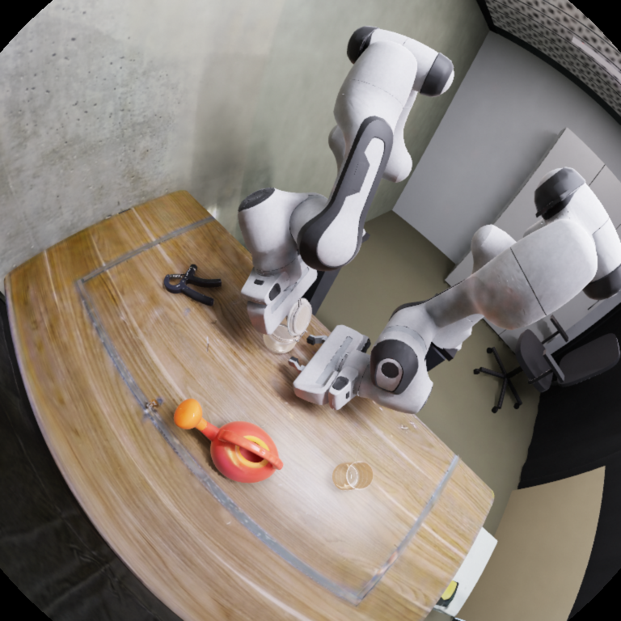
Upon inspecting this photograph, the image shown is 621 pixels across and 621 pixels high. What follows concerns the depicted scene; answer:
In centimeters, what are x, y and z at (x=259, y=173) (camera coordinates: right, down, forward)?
(-23.5, -62.6, 115.1)

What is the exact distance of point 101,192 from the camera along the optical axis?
642 mm

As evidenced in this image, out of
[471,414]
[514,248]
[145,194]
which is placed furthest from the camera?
[471,414]

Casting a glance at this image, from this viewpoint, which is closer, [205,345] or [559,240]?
[559,240]

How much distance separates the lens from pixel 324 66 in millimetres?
865

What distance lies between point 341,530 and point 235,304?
23.28 inches

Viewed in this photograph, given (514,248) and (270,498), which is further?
(270,498)

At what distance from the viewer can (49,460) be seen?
0.34 m

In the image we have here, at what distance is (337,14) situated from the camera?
647 mm

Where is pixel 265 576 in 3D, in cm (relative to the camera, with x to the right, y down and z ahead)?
(-8.7, 51.5, 35.7)

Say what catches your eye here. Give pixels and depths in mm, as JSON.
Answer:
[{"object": "black hand grip exerciser", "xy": [192, 272], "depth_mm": 684}, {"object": "red watering can", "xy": [248, 448], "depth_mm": 383}, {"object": "clear jar", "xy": [290, 330], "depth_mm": 542}, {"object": "clear cup", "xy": [358, 470], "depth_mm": 537}]

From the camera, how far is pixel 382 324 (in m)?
1.99

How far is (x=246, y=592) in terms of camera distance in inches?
12.82

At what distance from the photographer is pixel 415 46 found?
316 mm

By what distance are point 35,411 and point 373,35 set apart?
3.372ft

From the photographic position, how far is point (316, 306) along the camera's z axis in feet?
4.12

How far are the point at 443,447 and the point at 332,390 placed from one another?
0.40 m

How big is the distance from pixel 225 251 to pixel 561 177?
813mm
